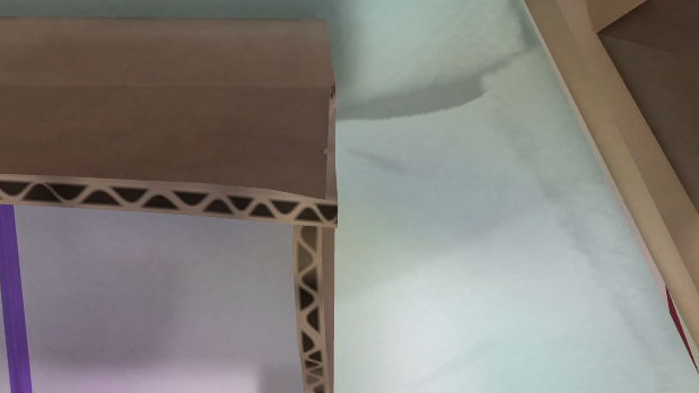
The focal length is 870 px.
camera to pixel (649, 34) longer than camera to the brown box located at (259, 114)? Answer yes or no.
Yes

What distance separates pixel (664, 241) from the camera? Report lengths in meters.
It's roughly 0.289 meters from the lens.

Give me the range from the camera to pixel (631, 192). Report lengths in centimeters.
Looks like 29.6 centimeters.

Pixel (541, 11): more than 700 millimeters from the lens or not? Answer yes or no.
No

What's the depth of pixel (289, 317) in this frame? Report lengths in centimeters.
It's about 17.5 centimeters away.

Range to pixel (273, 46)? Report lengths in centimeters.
Depth: 21.0 centimeters.

